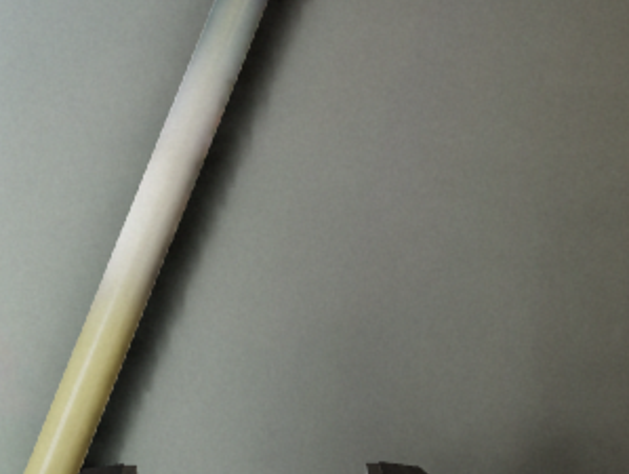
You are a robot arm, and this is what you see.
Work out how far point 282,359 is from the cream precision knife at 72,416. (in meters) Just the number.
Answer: 0.026
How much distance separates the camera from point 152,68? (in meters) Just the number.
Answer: 0.137
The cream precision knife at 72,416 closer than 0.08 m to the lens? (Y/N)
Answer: N
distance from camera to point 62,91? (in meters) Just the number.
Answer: 0.136
